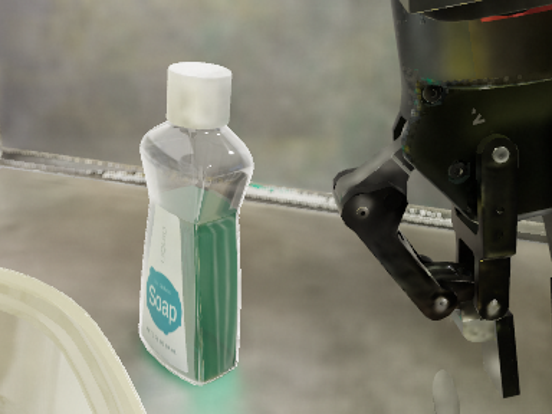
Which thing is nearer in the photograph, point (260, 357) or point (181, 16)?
point (260, 357)

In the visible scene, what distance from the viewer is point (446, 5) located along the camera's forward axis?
4.07 inches

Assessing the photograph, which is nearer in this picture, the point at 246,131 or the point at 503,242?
the point at 503,242

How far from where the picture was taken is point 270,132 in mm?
406

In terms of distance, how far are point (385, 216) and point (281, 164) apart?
0.697 ft

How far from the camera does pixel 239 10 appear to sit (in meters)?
0.379

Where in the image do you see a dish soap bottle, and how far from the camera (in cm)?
[180, 266], 24.4 cm

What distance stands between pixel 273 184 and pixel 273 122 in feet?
0.139

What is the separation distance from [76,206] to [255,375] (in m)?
0.179

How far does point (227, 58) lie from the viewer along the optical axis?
39.1cm

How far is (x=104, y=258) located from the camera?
0.341m

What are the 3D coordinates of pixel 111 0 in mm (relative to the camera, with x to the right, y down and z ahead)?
(-99, -125, 386)

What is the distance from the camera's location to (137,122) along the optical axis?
41.4 cm

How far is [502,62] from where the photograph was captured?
0.170 metres

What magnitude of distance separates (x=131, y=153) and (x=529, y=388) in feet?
0.922

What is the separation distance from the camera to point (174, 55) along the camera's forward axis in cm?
39.4

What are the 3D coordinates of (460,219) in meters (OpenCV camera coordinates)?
(0.068, 0.004, 0.228)

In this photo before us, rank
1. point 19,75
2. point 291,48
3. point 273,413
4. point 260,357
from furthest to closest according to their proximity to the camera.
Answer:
1. point 19,75
2. point 291,48
3. point 260,357
4. point 273,413
